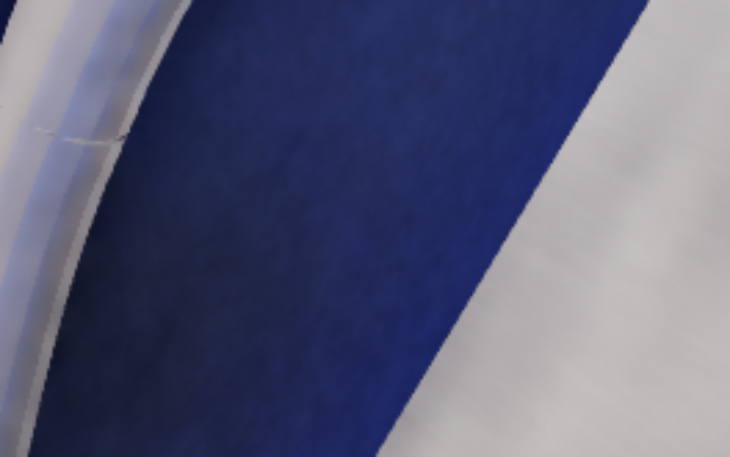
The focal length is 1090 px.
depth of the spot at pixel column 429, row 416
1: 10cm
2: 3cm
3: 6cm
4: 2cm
1: 10cm

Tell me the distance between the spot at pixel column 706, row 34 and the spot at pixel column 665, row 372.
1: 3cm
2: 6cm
1: 3cm

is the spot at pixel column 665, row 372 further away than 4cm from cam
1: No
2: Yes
2: Yes

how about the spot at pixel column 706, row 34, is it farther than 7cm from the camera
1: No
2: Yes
2: Yes

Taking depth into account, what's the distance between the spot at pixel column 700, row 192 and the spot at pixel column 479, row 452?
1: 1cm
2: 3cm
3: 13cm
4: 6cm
2: 3cm

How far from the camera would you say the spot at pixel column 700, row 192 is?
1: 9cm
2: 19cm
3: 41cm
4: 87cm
1: 9cm

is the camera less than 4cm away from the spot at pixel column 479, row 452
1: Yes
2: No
2: No

